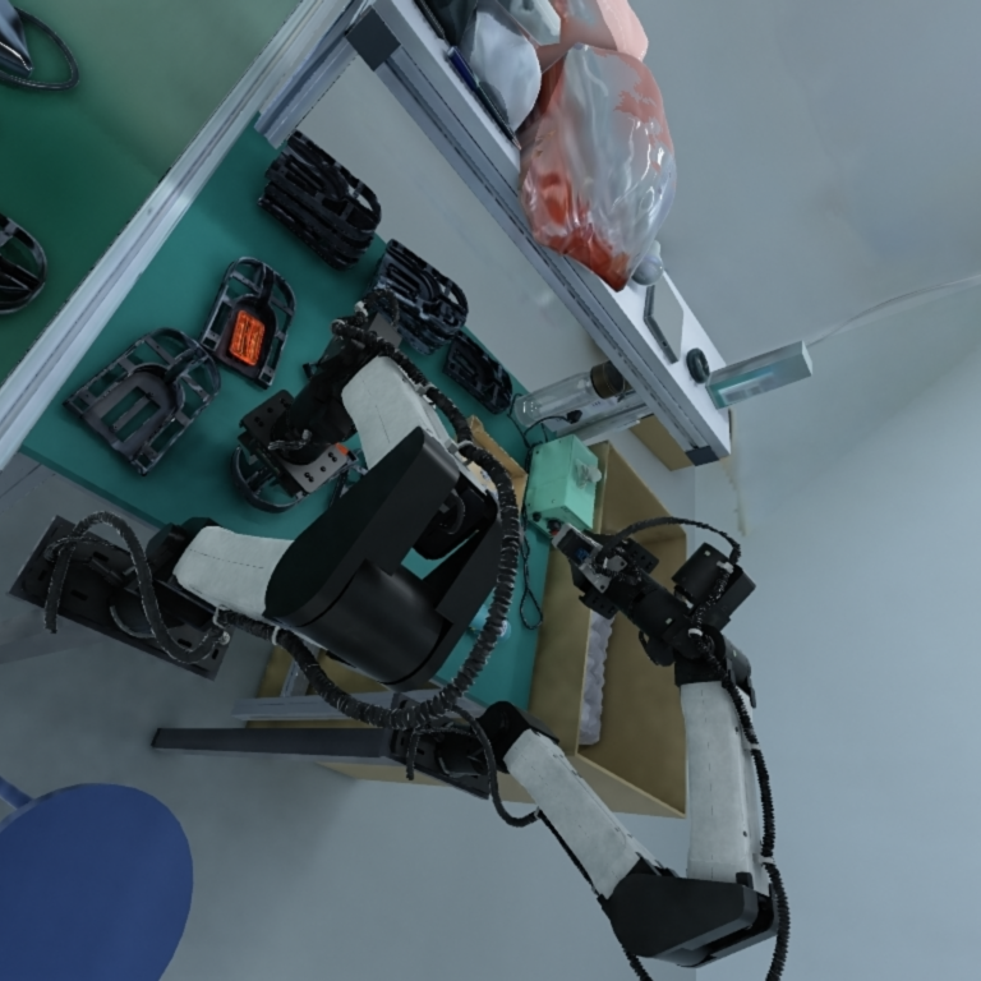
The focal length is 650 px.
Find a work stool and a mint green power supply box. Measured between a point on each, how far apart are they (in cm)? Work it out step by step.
Work stool: at (65, 856), depth: about 87.4 cm
Mint green power supply box: at (556, 501), depth: about 112.6 cm
Gap across the image: about 85.5 cm
Depth gap = 112.6 - 87.4 = 25.2 cm
Straight-line distance = sqrt(gap across the image^2 + depth gap^2) = sqrt(85.5^2 + 25.2^2) = 89.1 cm
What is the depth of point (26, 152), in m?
0.678
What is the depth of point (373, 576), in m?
0.333
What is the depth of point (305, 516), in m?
0.819
